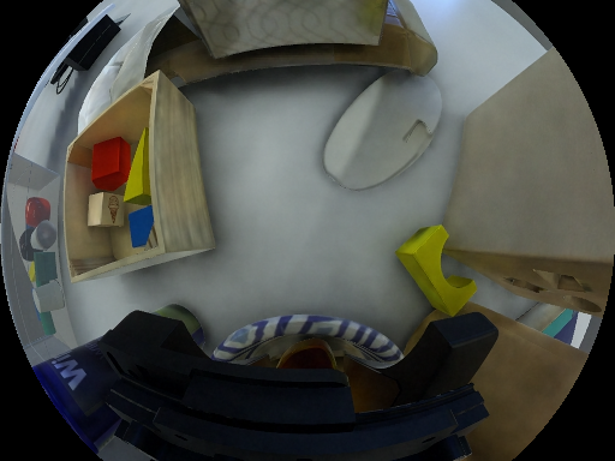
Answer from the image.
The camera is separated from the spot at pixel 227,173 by 6.0 in.
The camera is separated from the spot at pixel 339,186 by 5.9 in.
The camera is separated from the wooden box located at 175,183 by 4.4 in.
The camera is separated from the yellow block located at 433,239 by 4.6 in.
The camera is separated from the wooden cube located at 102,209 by 4.8 in.
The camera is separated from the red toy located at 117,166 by 5.1 in.
